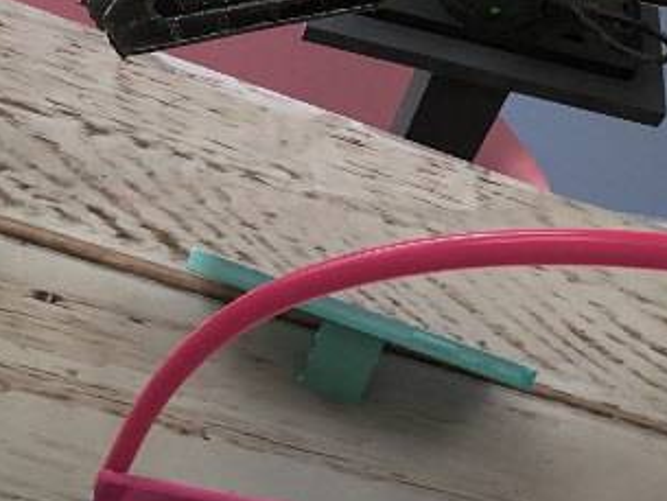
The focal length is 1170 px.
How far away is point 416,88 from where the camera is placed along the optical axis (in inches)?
30.86

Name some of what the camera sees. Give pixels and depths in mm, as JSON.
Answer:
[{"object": "phone", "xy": [350, 370], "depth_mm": 549}]

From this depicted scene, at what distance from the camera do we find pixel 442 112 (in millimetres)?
766

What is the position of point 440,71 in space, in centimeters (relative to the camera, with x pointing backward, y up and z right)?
(-70.7, 10.7, 6.4)

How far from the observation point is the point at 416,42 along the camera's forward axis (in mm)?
702

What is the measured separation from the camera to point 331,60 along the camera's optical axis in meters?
1.211

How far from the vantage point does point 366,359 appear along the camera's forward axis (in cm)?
54.4

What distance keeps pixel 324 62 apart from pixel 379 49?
51.8 centimetres

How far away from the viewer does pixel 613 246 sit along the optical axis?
217mm

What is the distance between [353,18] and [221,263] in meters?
0.249

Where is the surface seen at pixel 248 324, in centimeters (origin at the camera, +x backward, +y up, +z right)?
(-25.3, -1.6, -1.8)

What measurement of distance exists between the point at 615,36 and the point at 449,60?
0.362ft

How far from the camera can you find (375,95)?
120.0 cm

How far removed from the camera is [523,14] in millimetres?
706

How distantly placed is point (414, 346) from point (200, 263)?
0.328ft
